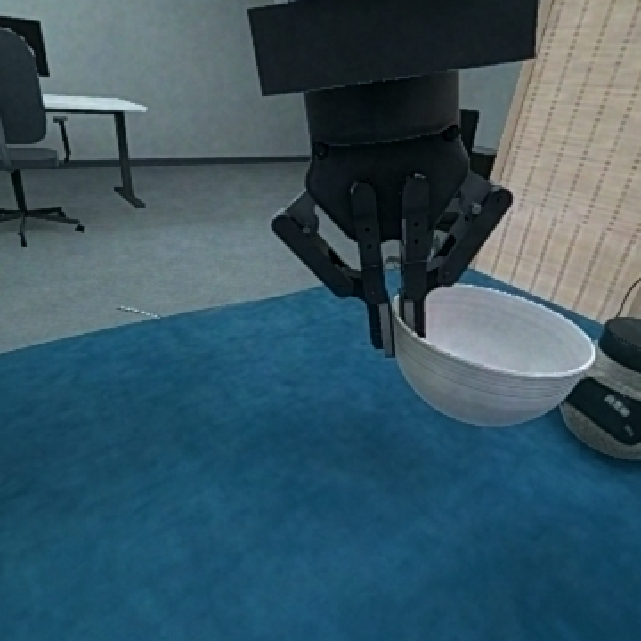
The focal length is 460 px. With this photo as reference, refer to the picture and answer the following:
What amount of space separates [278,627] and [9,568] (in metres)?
0.151

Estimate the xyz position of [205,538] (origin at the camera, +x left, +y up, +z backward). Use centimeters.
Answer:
(6.8, -13.1, -27.9)

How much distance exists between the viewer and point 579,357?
263 mm

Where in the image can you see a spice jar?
[618,397]

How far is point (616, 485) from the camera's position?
33.8 centimetres

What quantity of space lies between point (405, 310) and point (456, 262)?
3.9 centimetres

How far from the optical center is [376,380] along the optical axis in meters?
0.438

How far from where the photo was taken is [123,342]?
46.6 centimetres

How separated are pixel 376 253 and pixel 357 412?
0.629 feet

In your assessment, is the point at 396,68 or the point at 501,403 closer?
the point at 396,68

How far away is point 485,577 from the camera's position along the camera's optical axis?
0.267 metres

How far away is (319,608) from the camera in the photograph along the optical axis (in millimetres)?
246

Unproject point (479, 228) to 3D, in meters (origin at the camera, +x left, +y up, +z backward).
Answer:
(-0.084, 0.048, -0.236)

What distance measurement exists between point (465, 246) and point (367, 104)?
0.302 feet

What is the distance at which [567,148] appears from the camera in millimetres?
1117

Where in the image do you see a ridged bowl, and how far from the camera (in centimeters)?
[506,380], 22.3 centimeters

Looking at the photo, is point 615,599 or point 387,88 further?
point 615,599

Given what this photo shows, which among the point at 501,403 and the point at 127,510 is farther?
the point at 127,510

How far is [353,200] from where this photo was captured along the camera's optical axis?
8.87 inches
